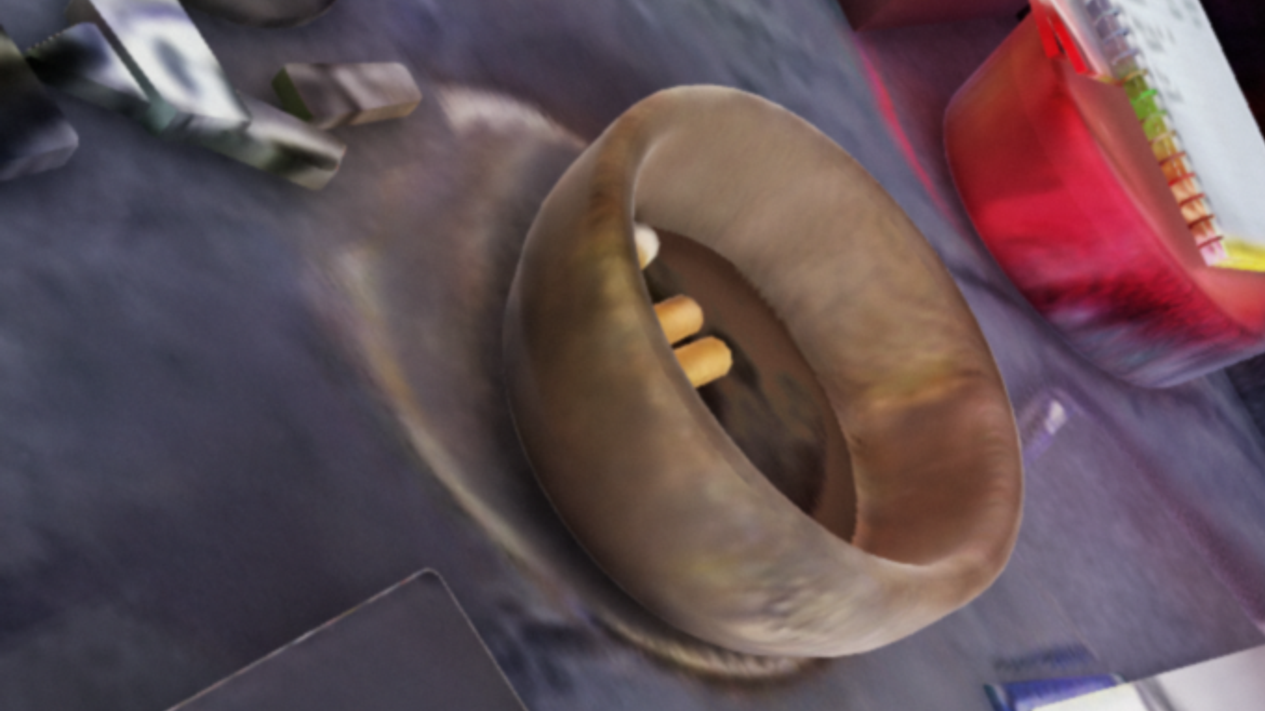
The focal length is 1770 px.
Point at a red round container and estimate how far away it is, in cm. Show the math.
Position in the image: (985, 170)
Edge pixels: (962, 87), (1181, 383)
Span in the image = √((1181 - 962)² + (383 - 87)²) = 368 px
True span ≈ 10.8 cm
Depth = focal length × true span / span in the image = 1770 × 10.8 / 368 = 51.9 cm
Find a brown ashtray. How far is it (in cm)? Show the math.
Position in the image: (754, 536)
Edge pixels: (578, 158), (928, 625)
Span in the image = √((928 - 578)² + (625 - 158)²) = 584 px
True span ≈ 10.2 cm
Depth = focal length × true span / span in the image = 1770 × 10.2 / 584 = 30.9 cm
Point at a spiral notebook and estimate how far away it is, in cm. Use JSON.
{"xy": [1230, 188], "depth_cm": 50.6}
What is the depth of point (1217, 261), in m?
0.478
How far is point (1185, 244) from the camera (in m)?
0.488
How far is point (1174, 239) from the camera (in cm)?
48.4
